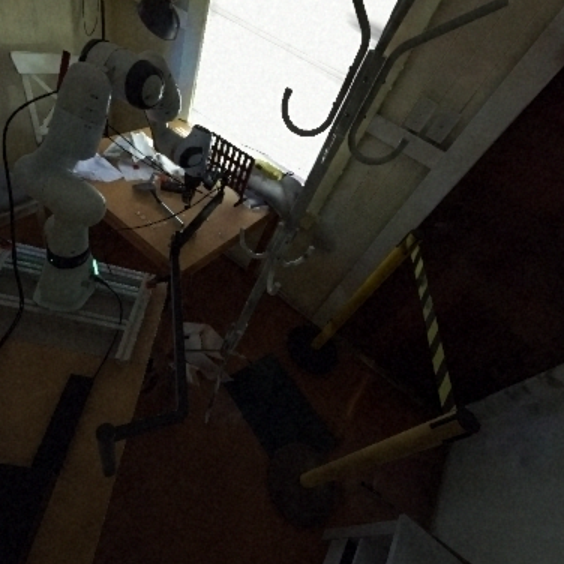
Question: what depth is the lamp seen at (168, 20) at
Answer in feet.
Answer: 4.7ft.

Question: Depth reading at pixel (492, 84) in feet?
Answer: 4.3ft.

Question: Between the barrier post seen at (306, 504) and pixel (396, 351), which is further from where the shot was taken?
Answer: Pixel (396, 351).

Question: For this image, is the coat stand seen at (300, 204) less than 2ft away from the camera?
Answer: Nope.

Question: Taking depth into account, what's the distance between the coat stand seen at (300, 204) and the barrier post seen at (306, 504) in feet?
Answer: 4.5ft.

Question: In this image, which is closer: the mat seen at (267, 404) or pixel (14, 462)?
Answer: Pixel (14, 462).

